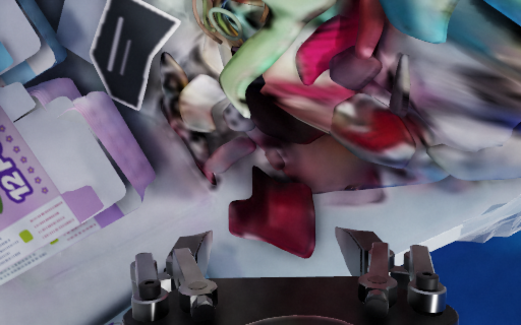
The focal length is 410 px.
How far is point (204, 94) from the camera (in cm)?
25.0
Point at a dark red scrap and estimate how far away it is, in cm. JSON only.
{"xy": [274, 210], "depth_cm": 27.2}
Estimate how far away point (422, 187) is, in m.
0.28
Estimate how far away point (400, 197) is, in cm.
27.8
